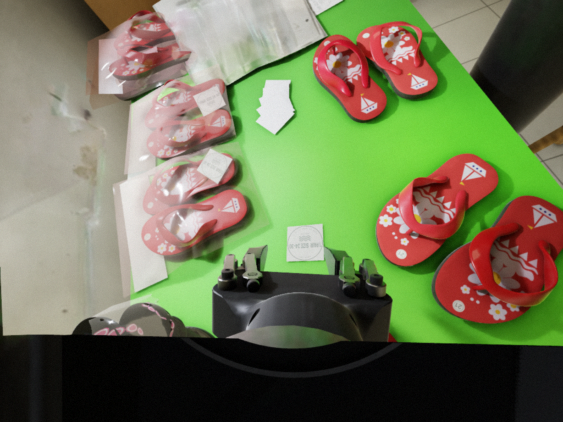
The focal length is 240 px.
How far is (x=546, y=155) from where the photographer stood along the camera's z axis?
38.11 inches

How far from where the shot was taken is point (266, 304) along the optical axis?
0.319 ft

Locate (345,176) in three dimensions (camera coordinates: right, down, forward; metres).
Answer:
(0.092, -0.050, 0.343)

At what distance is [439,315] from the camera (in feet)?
0.860

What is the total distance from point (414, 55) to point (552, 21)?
0.460 feet

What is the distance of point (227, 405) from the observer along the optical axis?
0.049 feet

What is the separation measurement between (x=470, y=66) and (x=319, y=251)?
1461mm

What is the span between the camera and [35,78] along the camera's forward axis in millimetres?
787

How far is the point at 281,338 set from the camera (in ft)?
0.159

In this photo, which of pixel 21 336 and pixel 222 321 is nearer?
pixel 21 336

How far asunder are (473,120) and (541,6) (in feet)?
0.415

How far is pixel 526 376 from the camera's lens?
0.047 ft

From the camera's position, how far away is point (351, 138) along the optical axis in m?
0.362

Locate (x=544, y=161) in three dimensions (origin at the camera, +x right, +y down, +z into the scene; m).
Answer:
(1.058, -0.198, 0.962)

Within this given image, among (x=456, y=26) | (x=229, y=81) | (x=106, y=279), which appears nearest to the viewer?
(x=229, y=81)

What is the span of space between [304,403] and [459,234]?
1.123 ft

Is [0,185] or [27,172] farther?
[27,172]
